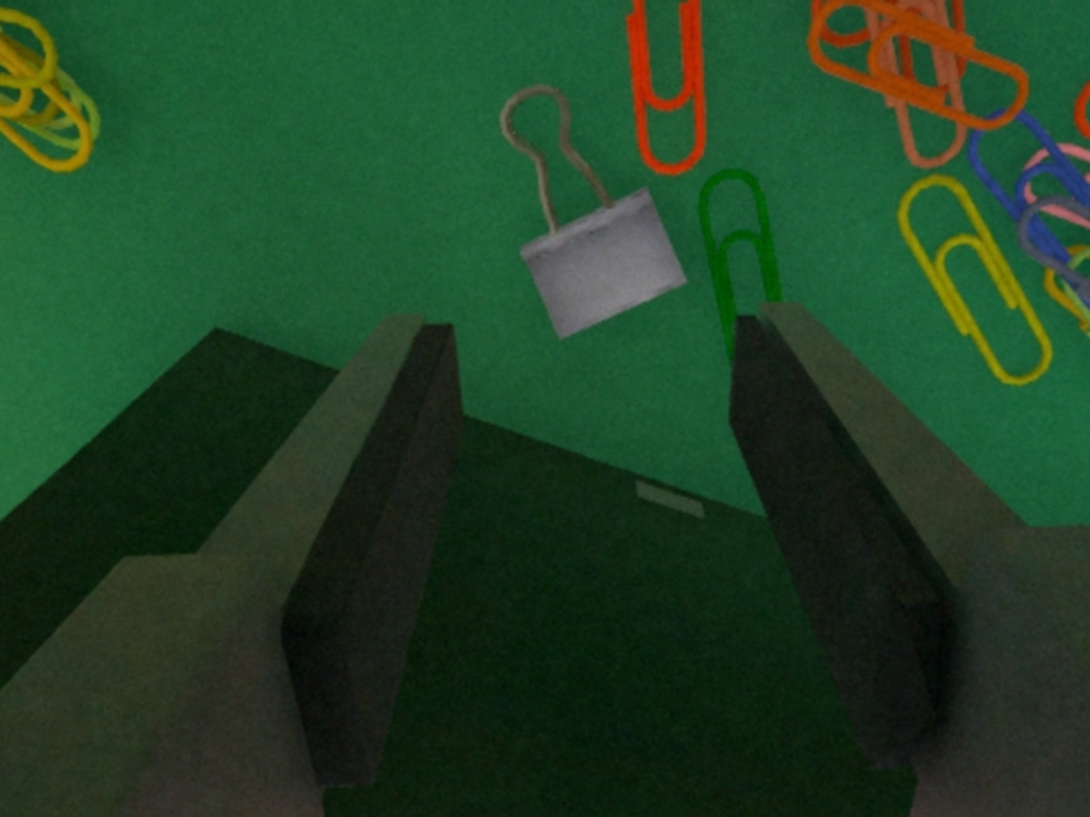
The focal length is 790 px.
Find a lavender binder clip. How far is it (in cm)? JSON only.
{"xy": [566, 266], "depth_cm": 9.4}
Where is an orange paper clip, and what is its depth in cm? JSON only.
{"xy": [893, 89], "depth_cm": 8.6}
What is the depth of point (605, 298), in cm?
9.3
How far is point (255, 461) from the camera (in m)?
0.08
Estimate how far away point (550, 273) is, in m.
0.09
